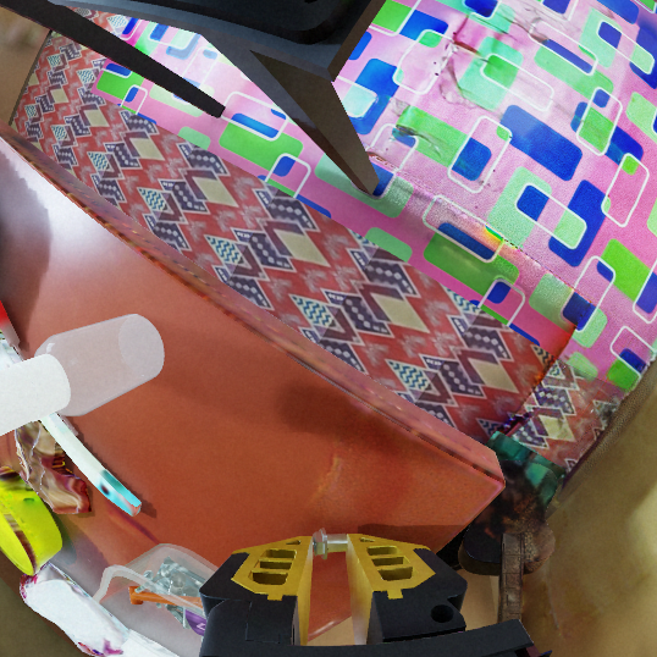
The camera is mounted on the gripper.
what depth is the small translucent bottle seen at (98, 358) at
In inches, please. 4.5 inches
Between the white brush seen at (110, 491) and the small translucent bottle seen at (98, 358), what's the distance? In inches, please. 4.4 inches
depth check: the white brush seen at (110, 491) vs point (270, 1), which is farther the white brush seen at (110, 491)
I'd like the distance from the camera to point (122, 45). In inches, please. 19.1 inches
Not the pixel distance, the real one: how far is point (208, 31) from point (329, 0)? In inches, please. 2.1 inches
